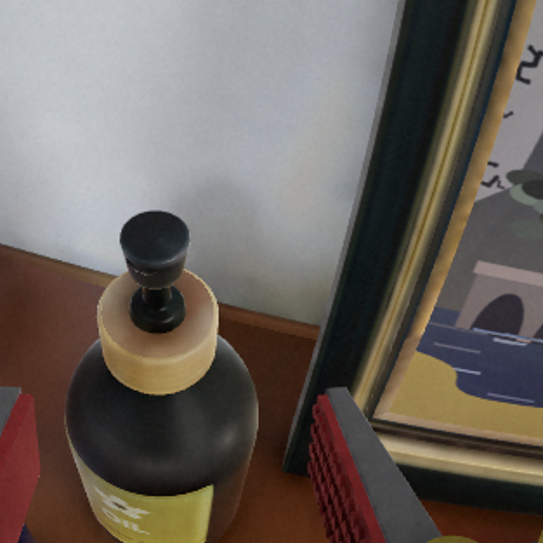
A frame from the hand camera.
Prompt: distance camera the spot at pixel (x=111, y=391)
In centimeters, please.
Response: 22.8 cm.

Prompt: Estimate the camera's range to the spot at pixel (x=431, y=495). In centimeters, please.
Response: 34.7 cm.

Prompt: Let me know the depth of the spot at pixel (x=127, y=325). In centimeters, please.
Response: 20.5 cm.

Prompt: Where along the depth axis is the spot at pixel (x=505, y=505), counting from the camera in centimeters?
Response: 34.4 cm.

